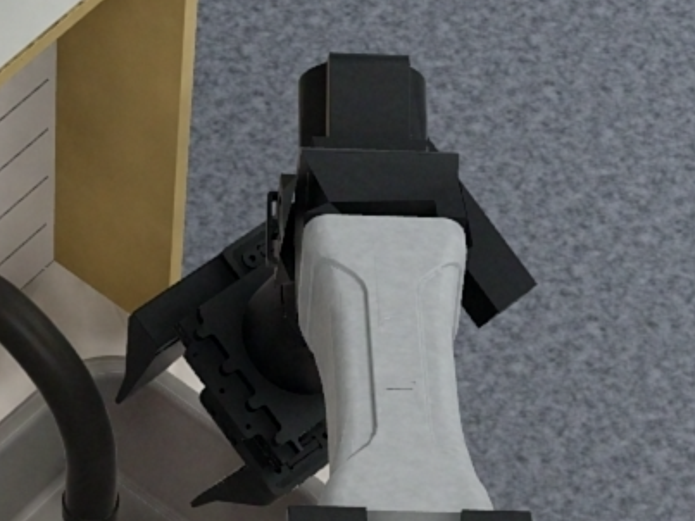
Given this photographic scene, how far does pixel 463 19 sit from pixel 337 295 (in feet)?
4.62

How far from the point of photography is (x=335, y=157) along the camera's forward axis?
1.47 m

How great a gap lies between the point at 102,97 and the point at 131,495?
233mm

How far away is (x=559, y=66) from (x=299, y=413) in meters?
1.20

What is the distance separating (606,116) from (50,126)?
1071mm

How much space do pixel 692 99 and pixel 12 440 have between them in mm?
1123

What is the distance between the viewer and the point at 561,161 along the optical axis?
8.905 ft

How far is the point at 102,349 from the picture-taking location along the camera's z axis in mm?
1788

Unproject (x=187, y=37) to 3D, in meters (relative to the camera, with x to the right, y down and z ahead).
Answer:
(-0.073, -0.101, 1.613)

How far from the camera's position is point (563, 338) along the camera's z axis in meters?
2.61

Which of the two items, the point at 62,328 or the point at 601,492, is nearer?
the point at 62,328

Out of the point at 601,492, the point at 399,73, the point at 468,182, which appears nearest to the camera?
the point at 399,73

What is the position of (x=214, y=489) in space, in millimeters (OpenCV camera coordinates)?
(-62, 106, 1658)

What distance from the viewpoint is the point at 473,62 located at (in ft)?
9.08

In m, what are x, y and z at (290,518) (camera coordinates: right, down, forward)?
(-0.021, 0.093, 1.287)

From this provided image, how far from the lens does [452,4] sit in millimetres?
2803

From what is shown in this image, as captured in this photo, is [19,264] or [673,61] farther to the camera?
[673,61]

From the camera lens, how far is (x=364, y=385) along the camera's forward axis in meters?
1.36

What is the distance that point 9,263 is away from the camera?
1779 millimetres

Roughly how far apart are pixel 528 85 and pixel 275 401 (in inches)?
46.37

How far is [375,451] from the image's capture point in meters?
1.32

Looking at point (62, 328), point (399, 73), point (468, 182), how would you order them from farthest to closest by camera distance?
point (468, 182), point (62, 328), point (399, 73)
